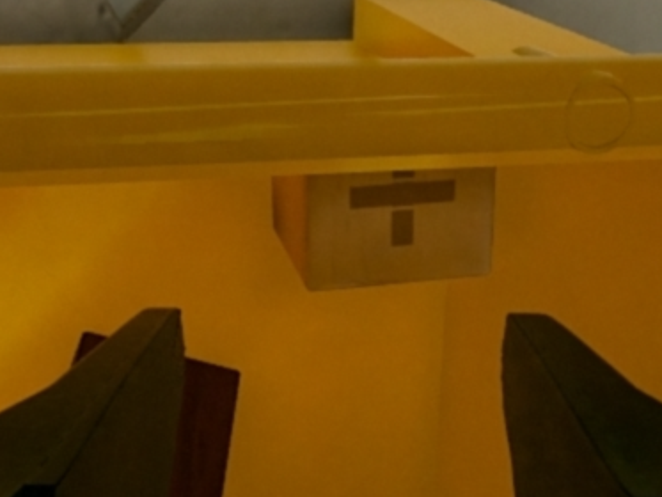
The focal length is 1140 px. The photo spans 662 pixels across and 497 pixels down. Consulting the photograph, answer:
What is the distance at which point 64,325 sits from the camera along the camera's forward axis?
198 mm

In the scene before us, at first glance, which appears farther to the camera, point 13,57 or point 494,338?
point 494,338

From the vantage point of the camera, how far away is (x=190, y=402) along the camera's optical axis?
20.1 cm

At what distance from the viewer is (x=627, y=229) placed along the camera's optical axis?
15.6 cm

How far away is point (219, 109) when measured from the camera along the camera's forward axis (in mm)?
113

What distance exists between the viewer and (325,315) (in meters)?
0.21

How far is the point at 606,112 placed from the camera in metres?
0.12

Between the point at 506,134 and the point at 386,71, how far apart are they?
0.048ft

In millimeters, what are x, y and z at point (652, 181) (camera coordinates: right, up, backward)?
(42, 9, -150)

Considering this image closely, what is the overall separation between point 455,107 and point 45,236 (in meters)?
0.10

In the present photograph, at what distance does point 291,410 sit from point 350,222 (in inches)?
2.21

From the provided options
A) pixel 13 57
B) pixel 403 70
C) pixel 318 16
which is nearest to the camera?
pixel 403 70

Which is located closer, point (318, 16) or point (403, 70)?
point (403, 70)

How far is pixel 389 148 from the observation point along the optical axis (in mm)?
119

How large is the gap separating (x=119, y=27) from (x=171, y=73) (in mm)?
77

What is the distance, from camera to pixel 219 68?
116 mm

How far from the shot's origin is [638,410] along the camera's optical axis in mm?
105

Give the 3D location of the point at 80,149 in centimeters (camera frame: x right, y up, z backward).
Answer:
(-2.4, 0.9, -11.1)

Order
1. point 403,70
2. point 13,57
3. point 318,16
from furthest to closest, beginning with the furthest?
point 318,16 → point 13,57 → point 403,70

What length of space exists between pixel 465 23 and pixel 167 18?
0.05m

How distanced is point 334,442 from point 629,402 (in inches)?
4.59

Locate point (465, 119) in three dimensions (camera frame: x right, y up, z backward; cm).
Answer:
(1.4, 1.3, -11.9)
